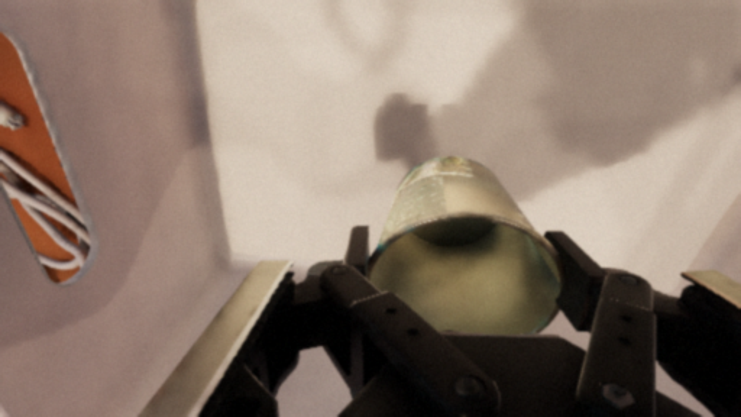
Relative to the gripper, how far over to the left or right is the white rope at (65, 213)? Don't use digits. Left: two hundred sixty-seven millimetres.
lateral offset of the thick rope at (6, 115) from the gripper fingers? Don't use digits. Left: two hundred seventy-one millimetres.
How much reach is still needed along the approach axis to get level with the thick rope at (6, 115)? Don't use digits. Ninety-two millimetres.
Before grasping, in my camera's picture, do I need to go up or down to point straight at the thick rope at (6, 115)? Up.
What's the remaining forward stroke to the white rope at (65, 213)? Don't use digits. One hundred eleven millimetres.
